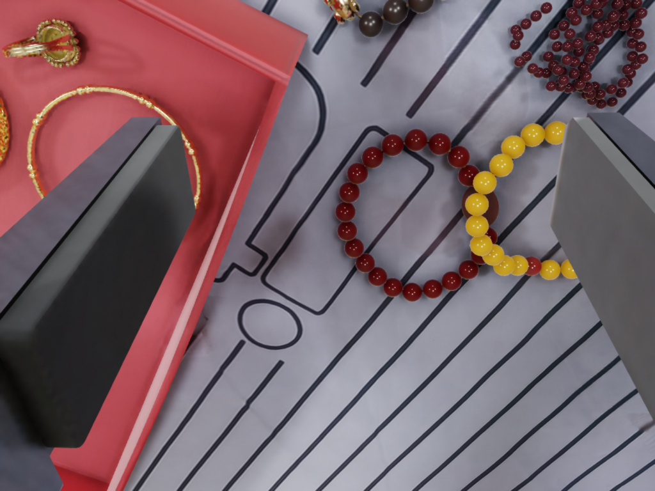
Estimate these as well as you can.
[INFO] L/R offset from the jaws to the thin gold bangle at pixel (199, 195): 57 mm to the left
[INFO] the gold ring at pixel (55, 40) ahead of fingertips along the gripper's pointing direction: 91 mm
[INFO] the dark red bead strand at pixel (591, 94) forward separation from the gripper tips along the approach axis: 102 mm
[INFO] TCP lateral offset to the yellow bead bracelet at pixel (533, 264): 66 mm to the right
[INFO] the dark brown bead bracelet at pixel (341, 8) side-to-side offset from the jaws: 7 mm to the left
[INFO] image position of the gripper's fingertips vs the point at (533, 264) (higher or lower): higher
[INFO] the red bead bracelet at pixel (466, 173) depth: 191 mm
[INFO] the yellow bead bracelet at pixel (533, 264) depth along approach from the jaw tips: 99 mm
